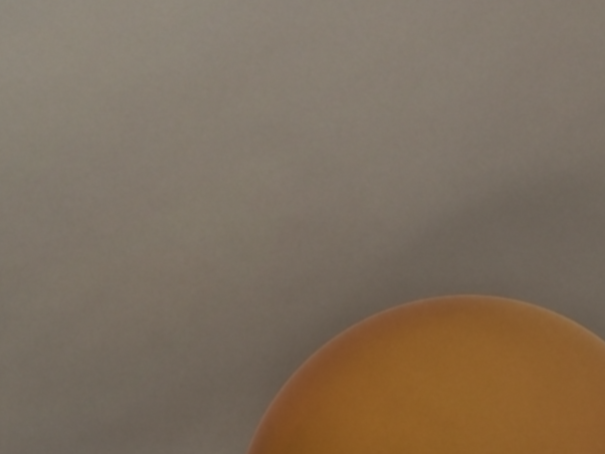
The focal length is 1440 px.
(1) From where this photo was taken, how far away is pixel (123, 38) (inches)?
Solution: about 8.9in
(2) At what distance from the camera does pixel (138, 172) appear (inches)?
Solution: about 9.2in
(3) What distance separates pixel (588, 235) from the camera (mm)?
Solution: about 268mm
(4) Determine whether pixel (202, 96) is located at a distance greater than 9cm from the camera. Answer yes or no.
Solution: yes
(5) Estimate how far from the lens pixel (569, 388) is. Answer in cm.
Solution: about 18.2cm
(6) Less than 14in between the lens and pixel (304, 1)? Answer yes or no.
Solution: yes
